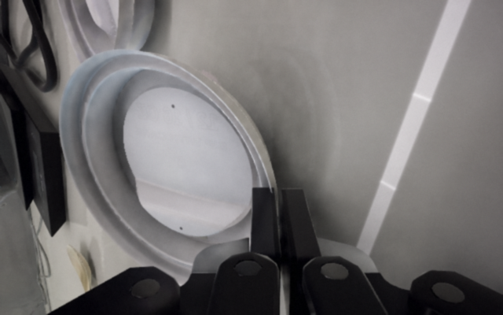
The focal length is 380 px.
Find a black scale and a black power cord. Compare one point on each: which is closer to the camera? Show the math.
Black scale: pixel (36, 135), depth ~ 32.9 cm
Black power cord: pixel (41, 41), depth ~ 29.0 cm
Depths: 29.0 < 32.9
Closer to the camera: black power cord
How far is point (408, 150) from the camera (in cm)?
9.2
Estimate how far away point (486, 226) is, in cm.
8.2
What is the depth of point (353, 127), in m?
0.10
